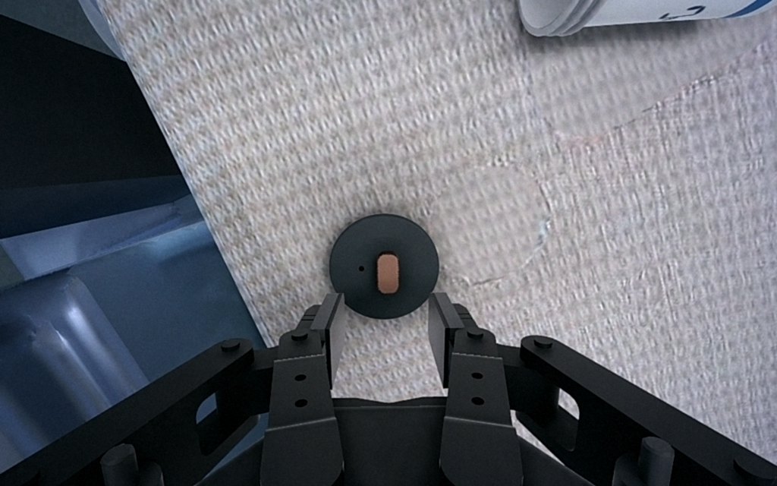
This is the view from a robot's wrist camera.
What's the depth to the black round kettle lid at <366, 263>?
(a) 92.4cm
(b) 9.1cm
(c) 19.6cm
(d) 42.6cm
(c)
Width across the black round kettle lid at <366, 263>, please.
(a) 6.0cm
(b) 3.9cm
(a)
